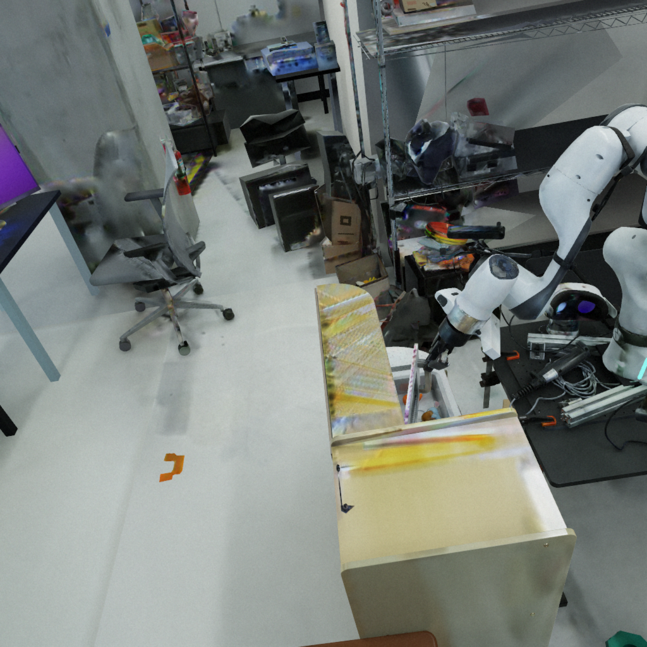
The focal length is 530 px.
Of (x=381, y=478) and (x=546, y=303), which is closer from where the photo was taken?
(x=381, y=478)

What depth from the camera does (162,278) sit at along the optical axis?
2.88 metres

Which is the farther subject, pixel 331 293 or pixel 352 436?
pixel 331 293

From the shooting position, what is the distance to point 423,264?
2550 mm

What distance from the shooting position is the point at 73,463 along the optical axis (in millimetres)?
2528

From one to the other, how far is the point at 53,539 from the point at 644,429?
2.21 meters

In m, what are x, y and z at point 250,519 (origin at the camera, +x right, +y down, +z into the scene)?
(-0.295, 0.790, 2.148)

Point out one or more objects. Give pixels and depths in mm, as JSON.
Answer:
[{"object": "headset", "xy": [574, 296], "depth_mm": 1563}, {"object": "grey chair", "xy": [167, 246], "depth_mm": 2649}]

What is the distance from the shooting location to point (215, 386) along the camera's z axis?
279.9 centimetres

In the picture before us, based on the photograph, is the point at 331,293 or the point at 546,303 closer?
the point at 546,303

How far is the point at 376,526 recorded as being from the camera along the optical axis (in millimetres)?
945

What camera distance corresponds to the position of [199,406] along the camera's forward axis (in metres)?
2.70

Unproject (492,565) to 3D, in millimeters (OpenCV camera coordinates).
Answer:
(288, 412, 906)

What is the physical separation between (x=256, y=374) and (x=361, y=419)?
1.72 metres

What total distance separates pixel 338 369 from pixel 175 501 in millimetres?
1336

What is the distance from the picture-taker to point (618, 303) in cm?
211.5

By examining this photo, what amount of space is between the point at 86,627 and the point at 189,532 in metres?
0.46

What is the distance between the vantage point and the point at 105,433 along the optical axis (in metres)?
2.65
